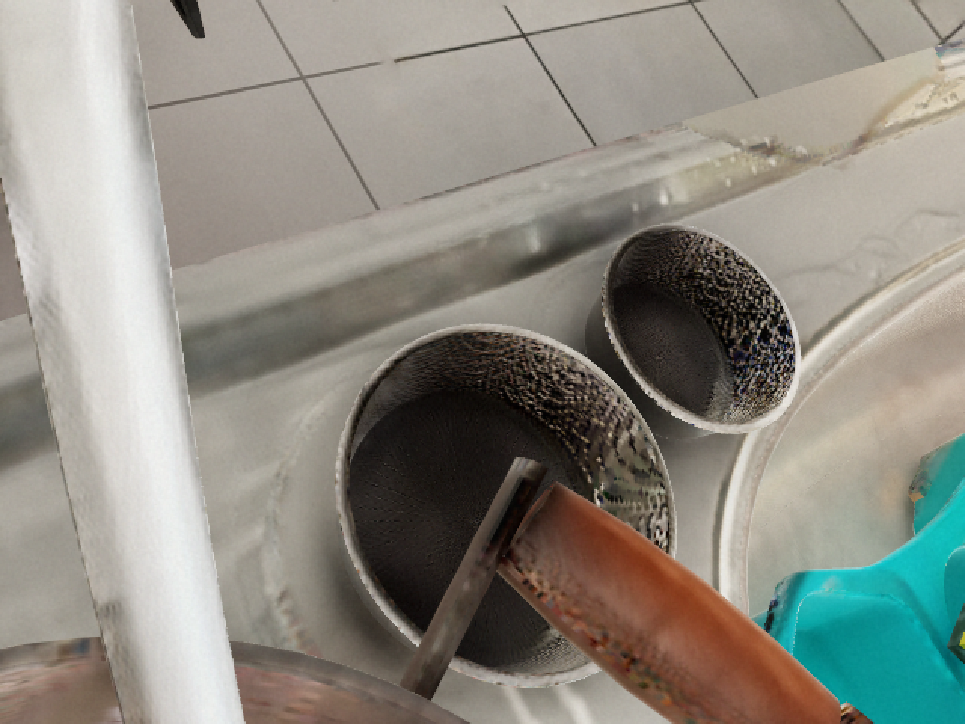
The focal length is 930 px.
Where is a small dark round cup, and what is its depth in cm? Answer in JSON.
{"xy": [709, 297], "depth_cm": 29.1}
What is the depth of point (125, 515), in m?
0.123
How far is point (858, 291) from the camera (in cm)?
33.1
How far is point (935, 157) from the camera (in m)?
0.384
